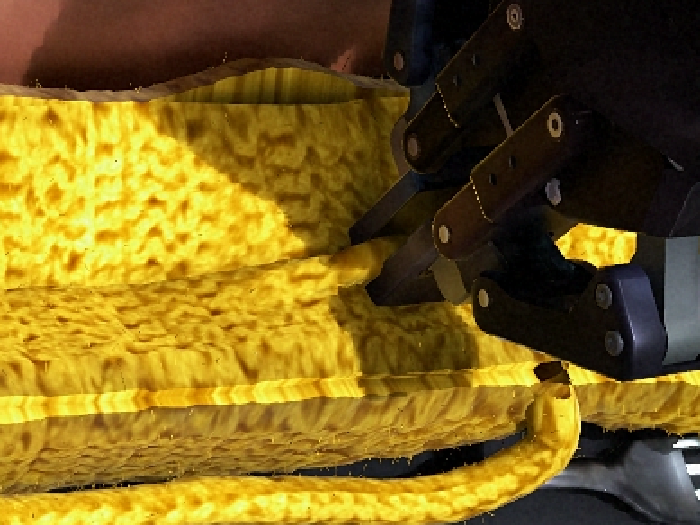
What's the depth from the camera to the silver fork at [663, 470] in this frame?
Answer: 86.5 centimetres
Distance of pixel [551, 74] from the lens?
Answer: 68.2 centimetres
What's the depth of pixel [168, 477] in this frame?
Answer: 80.0 centimetres
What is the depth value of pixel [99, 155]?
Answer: 78.3 centimetres
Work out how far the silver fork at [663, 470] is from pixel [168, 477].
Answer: 13.5 centimetres
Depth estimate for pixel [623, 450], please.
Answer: 85.7 centimetres
